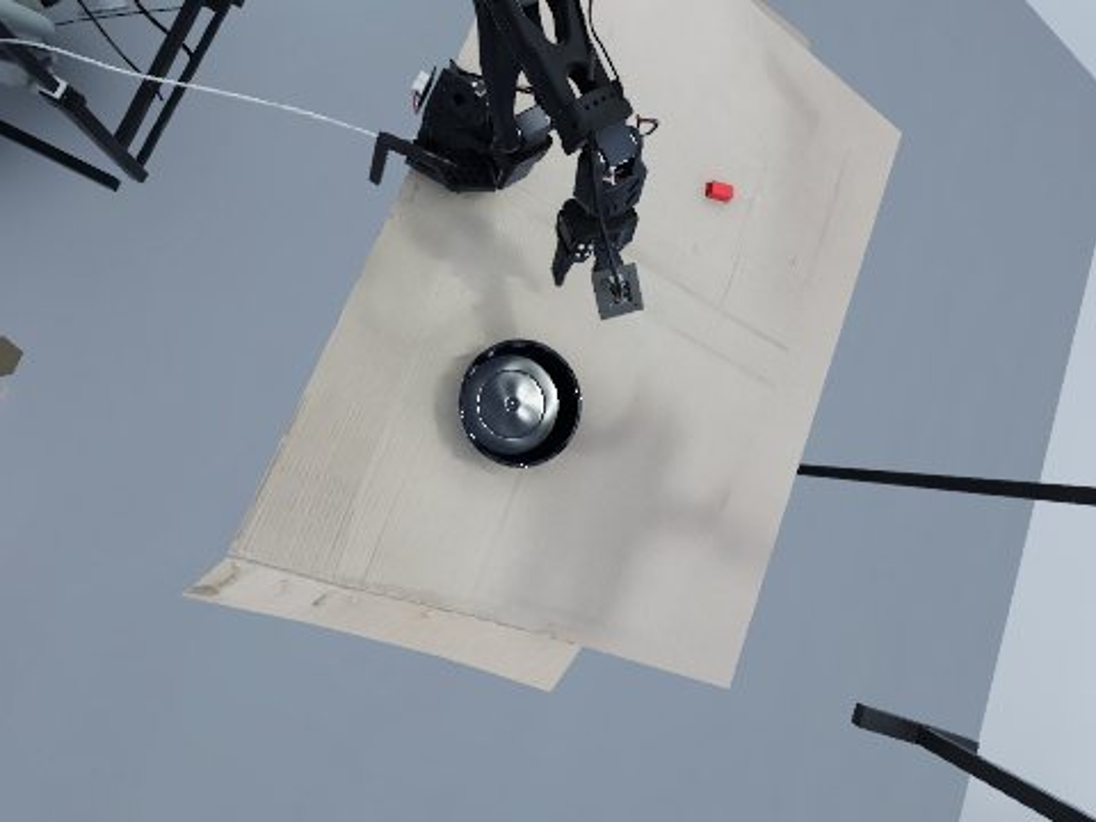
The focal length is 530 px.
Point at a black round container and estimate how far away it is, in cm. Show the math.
Pixel: (542, 414)
Endpoints: (475, 358), (563, 447)
Apparent size = sqrt((563 - 475)**2 + (447 - 358)**2) = 125 px
True size ~ 14.2 cm
Depth = focal length * true size / apparent size = 530 * 14.2 / 125 = 60.2 cm
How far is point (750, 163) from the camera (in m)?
0.757
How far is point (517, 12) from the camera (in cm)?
37.8
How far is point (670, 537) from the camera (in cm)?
70.2
